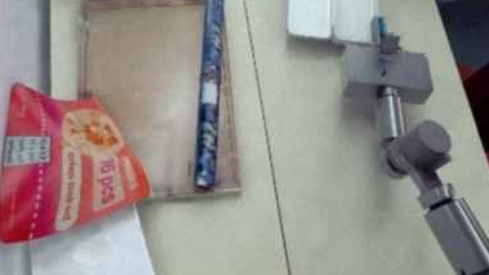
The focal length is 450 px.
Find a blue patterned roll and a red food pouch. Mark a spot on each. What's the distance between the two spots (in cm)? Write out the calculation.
Blue patterned roll: pixel (201, 178), depth ≈ 74.0 cm
Red food pouch: pixel (59, 163), depth ≈ 68.3 cm
Gap in the image plane ≈ 21.4 cm
Depth gap = 74.0 - 68.3 = 5.7 cm
Straight-line distance = √(gap in the image plane² + depth gap²) = √(21.4² + 5.7²) = 22.1 cm
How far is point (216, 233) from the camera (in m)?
0.769
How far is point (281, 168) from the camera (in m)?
0.813
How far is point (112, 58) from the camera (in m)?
0.849
